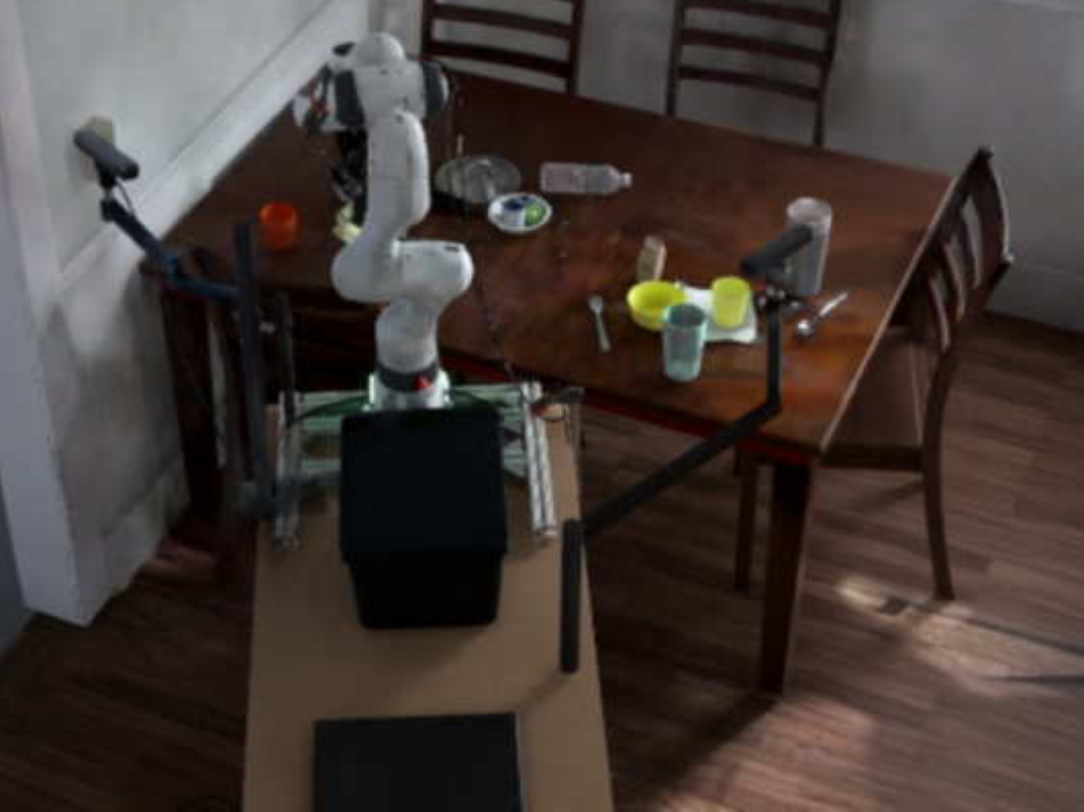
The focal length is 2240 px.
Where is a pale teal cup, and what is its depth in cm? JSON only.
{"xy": [678, 333], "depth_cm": 438.3}
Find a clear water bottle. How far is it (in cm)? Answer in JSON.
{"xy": [595, 174], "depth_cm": 495.1}
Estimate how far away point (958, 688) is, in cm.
481.0
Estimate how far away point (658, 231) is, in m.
4.872
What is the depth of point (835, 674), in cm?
485.5
